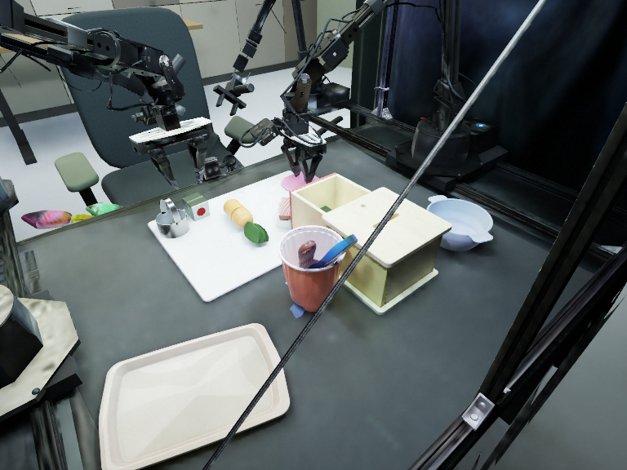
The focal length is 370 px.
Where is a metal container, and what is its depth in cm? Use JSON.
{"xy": [162, 218], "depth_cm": 75.2}
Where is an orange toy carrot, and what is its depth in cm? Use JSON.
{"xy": [255, 229], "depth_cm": 71.1}
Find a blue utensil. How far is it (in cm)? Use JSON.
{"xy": [327, 259], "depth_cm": 50.7}
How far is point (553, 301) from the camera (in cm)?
32.9
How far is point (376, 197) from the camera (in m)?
0.655
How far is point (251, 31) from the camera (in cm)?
107.1
